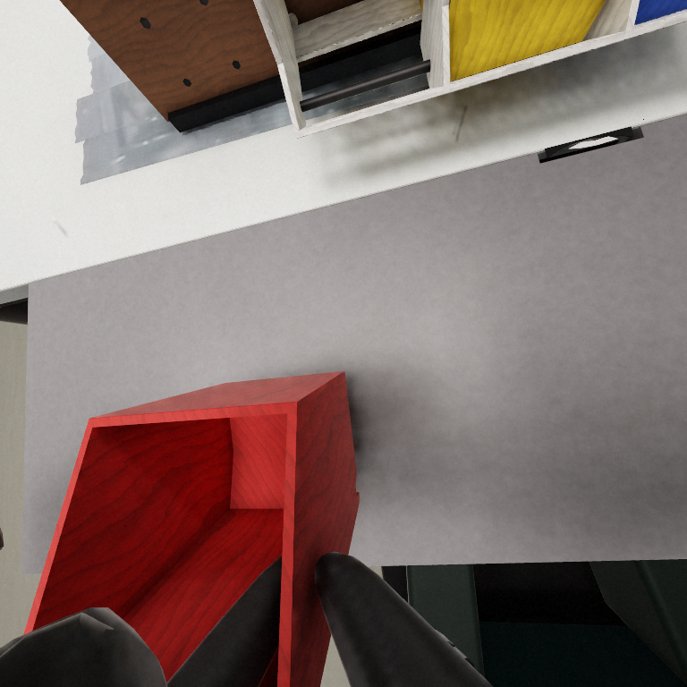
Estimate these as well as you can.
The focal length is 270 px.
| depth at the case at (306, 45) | 17 centimeters |
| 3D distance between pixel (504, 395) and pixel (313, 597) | 14 centimeters |
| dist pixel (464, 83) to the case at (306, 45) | 11 centimeters |
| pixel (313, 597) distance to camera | 7 centimeters |
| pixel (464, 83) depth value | 13 centimeters |
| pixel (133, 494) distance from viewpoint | 9 centimeters |
